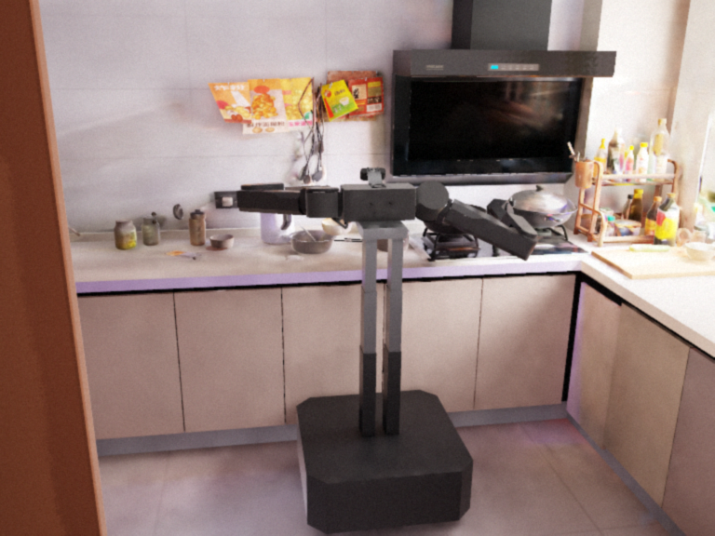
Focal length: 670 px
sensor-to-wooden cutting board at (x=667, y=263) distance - 9 feet.
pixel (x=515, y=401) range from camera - 10 feet.
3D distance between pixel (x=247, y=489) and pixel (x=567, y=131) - 7 feet.
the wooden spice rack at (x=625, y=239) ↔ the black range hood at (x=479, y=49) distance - 4 feet.
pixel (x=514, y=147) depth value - 10 feet.
